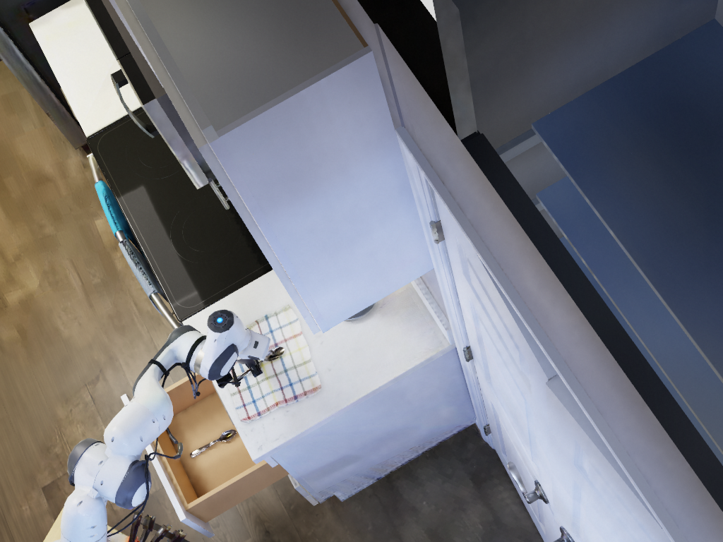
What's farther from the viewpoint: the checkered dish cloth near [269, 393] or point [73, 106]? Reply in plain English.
Point [73, 106] is further.

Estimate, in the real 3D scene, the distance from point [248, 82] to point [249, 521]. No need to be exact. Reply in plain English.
I'd say 2.4 m.

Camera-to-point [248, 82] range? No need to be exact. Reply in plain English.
Somewhere near 1.8 m.

